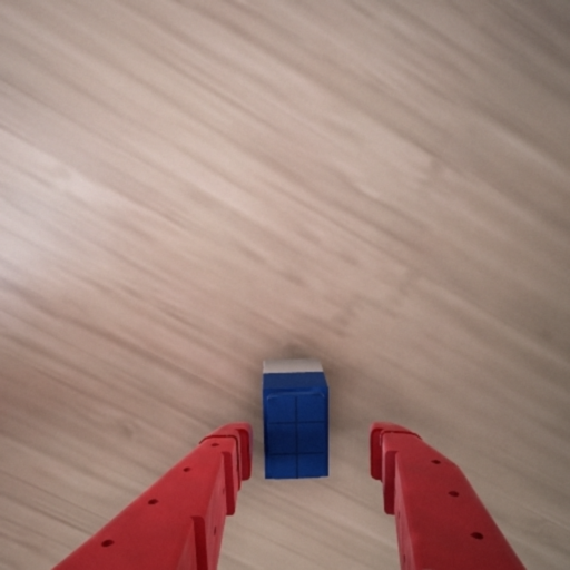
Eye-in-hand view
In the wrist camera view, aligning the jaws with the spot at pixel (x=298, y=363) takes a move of 0.1 cm left and 1.2 cm up.
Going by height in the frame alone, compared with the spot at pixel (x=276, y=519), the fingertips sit higher.
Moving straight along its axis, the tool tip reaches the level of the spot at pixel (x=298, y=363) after 1.5 cm.
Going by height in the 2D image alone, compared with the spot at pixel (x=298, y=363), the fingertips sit lower.
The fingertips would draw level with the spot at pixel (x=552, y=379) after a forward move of 2.1 cm.
